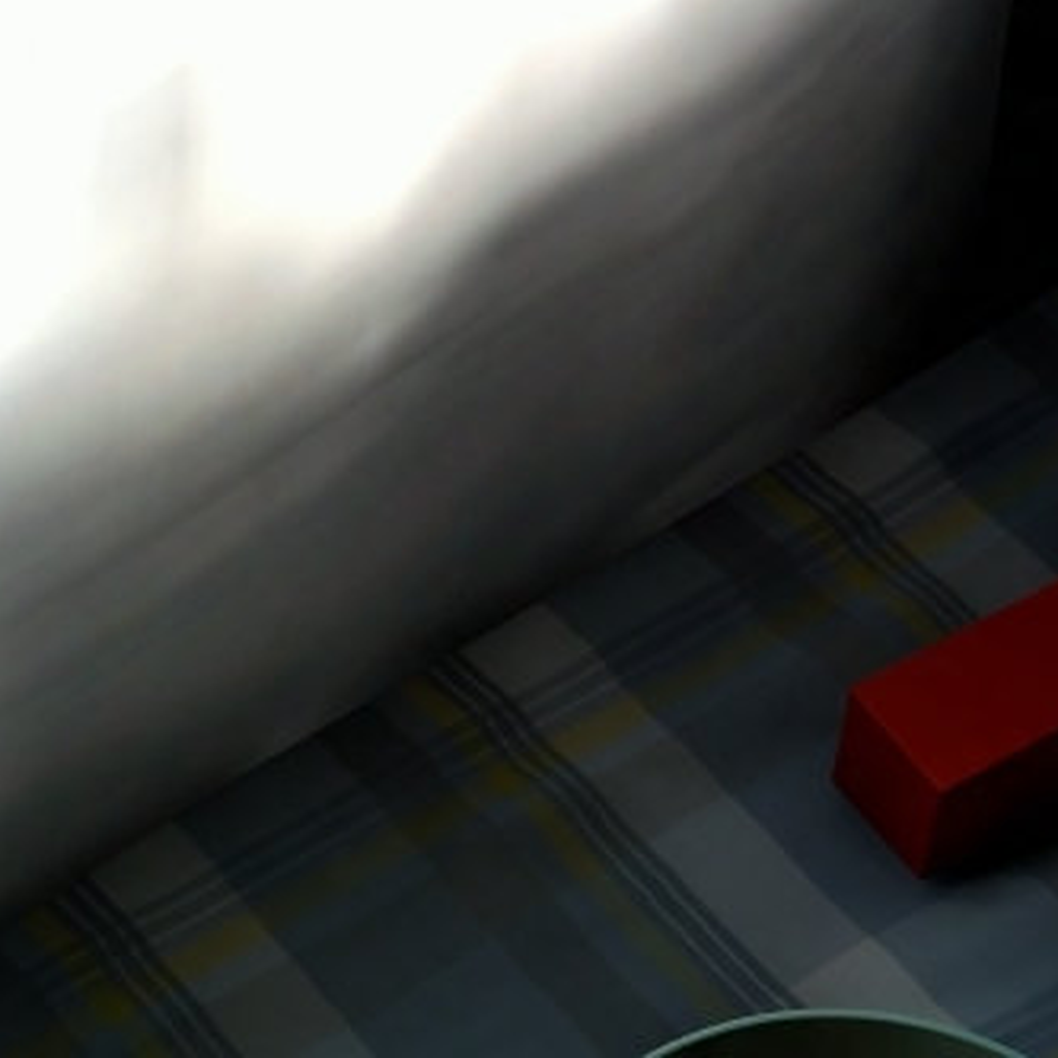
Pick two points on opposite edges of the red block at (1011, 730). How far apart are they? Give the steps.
Physical size ≈ 4.0 cm
Edges: (957, 631), (1054, 809)
Apparent size = √((1054 - 957)² + (809 - 631)²) = 203 px
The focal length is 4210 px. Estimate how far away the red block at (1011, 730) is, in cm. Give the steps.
Depth = focal length · physical size / apparent size = 4210 · 4.0 / 203 = 83.0 cm
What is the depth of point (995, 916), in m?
0.790
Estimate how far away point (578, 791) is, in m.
0.803
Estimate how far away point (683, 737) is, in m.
0.814
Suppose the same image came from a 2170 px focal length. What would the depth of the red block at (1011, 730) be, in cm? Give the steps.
Depth = focal length · physical size / apparent size = 2170 · 4.0 / 203 = 42.8 cm
